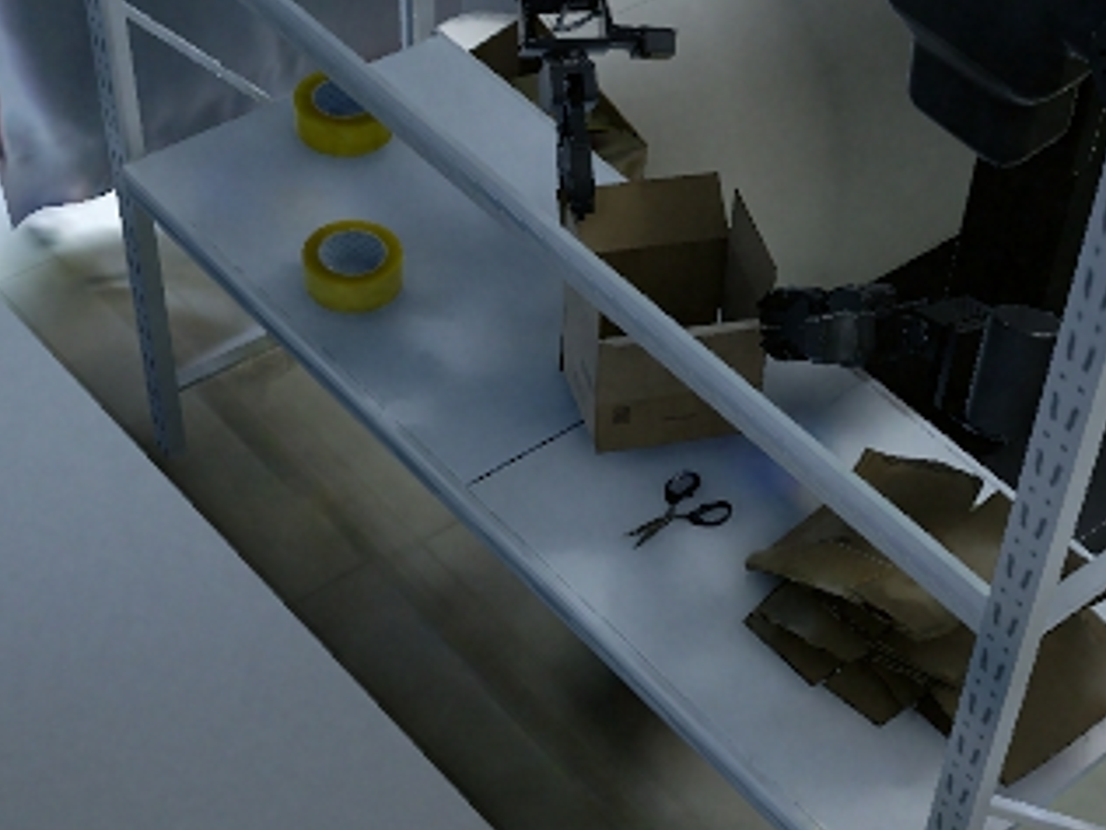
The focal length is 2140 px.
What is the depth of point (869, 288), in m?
2.180
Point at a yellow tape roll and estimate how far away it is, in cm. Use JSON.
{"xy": [344, 246], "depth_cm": 259.4}
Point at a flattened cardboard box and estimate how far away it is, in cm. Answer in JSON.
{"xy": [792, 607], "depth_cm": 226.4}
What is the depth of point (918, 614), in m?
2.166
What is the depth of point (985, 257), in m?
2.737
